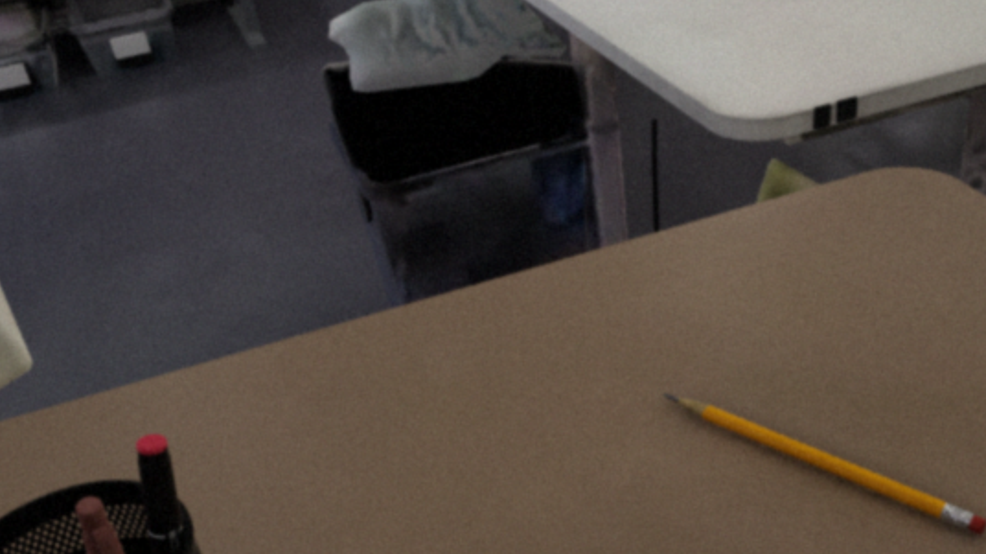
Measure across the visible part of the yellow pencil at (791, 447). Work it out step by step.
Real size ≈ 16.0 cm
Endpoints: (664, 394), (985, 528)
Size in the image = √((985 − 664)² + (528 − 394)²) = 348 px
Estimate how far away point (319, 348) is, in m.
0.63
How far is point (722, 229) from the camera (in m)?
0.68
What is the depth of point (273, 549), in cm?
49.6
